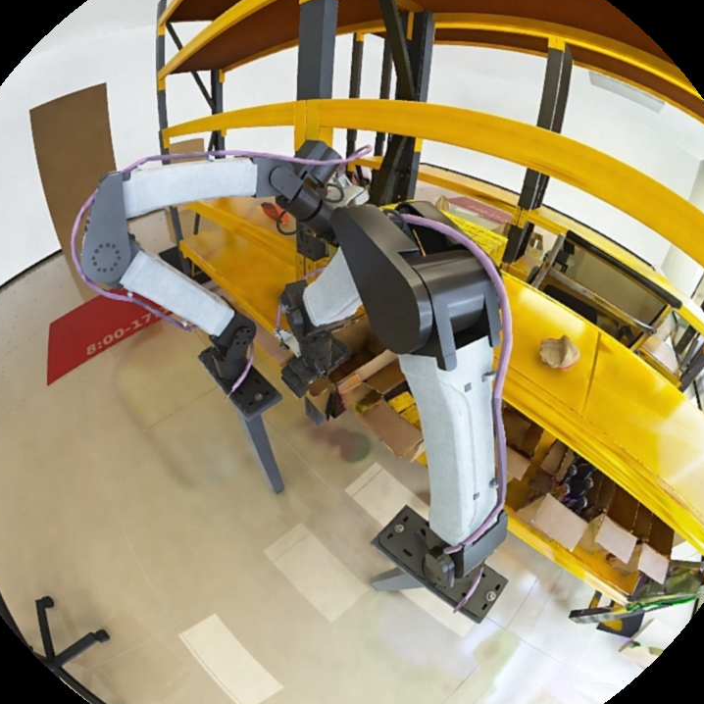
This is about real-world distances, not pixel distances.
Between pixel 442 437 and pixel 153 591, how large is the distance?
3.785 feet

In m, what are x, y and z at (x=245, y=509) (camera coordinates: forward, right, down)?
(0.940, -0.383, 0.570)

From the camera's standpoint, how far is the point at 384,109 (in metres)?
0.37

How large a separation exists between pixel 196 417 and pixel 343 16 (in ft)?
5.34

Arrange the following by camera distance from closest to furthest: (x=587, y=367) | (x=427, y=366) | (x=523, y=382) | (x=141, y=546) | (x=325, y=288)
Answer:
1. (x=427, y=366)
2. (x=325, y=288)
3. (x=523, y=382)
4. (x=587, y=367)
5. (x=141, y=546)

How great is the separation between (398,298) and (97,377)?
6.039 feet

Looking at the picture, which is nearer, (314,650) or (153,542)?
(314,650)

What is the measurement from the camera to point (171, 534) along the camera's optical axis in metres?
0.81

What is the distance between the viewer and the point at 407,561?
336 mm

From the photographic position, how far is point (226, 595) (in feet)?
2.29

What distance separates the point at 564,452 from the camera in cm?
59.5

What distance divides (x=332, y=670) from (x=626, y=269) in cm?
145.9

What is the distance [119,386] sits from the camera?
1.25 metres

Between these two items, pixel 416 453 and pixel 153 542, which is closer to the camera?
pixel 416 453

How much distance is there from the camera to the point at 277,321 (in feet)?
1.87

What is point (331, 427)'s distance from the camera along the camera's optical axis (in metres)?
1.23

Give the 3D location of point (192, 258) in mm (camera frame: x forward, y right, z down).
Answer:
(1514, -920, -542)
